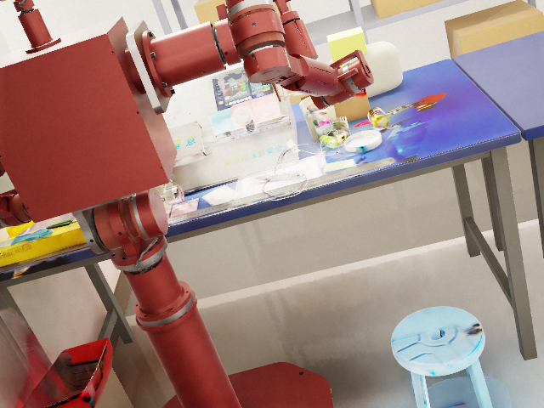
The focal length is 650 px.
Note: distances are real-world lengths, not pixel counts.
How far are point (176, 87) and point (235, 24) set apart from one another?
784 millimetres

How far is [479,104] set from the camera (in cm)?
176.9

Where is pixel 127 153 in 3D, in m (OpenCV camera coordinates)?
(-0.273, -0.095, 1.214)

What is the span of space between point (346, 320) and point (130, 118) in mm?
1405

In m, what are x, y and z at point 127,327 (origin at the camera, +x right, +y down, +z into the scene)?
(-0.585, 0.503, 2.621)

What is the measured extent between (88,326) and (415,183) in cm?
162.6

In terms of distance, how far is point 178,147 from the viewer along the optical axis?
1823 millimetres

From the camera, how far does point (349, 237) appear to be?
2.84 meters

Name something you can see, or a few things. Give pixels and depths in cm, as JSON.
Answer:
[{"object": "long steel ruler", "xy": [386, 161], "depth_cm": 162.7}, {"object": "small jar", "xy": [378, 118], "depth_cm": 180.5}, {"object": "low blue stool", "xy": [442, 351], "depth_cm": 167.3}, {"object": "pale yellow note paper", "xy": [343, 164], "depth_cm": 168.6}]

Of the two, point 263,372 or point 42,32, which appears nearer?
point 42,32

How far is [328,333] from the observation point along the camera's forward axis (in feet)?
7.59

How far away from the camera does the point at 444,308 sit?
5.960 ft

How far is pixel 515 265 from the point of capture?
70.05 inches

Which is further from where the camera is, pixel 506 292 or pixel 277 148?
pixel 506 292

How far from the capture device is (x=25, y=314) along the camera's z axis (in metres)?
2.04

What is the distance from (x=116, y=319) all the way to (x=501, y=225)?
152.8 centimetres

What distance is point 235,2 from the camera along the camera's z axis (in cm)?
117.9

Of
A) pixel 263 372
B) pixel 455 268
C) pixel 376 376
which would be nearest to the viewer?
pixel 263 372
